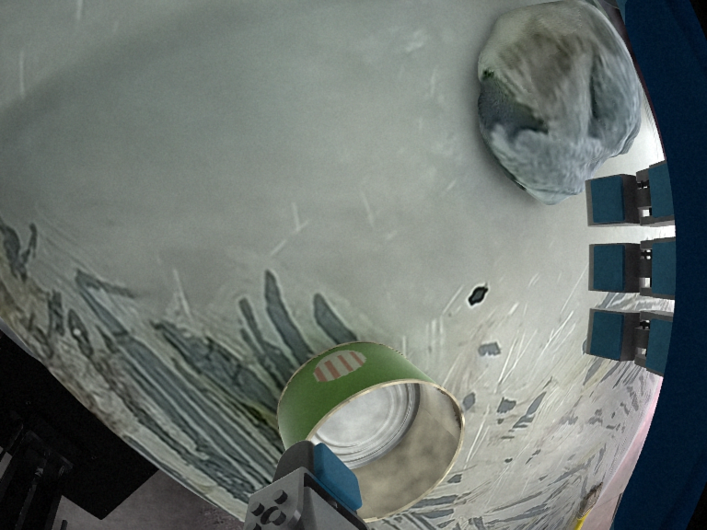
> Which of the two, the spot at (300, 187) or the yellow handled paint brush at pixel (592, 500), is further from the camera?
The yellow handled paint brush at pixel (592, 500).
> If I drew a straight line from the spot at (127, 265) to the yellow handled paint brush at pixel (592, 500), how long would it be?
Approximately 76.6 centimeters.
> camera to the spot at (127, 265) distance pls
Approximately 16.6 centimeters.
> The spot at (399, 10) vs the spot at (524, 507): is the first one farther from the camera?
Nope.
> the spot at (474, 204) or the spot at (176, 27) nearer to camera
The spot at (176, 27).
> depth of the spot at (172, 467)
Approximately 18.9 centimeters.
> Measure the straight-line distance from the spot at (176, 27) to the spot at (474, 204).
Approximately 21.6 centimeters.
